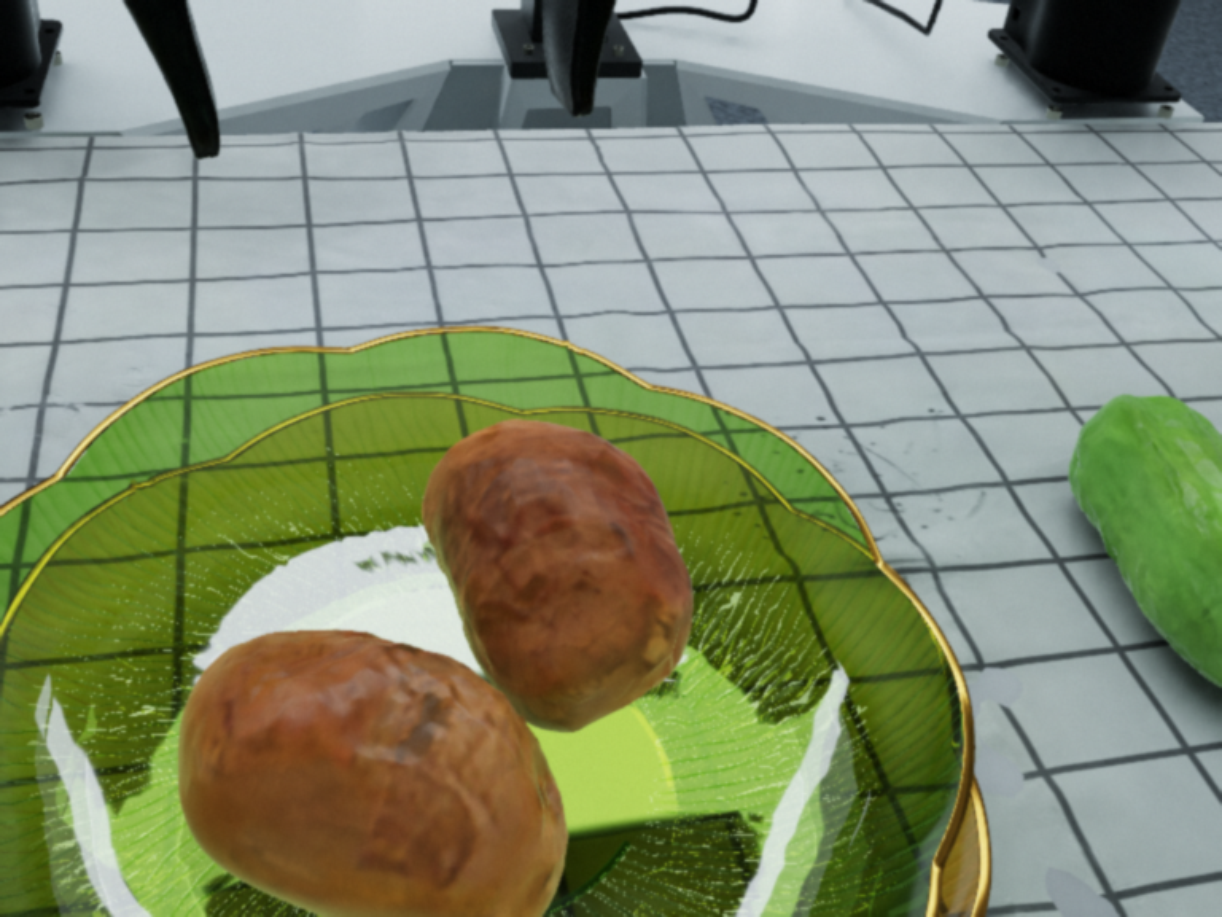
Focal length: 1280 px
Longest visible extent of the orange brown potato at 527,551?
0.083 m
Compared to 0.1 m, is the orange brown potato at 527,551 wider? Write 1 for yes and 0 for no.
0
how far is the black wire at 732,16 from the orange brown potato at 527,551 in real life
0.538 m
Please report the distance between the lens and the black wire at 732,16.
0.758 m
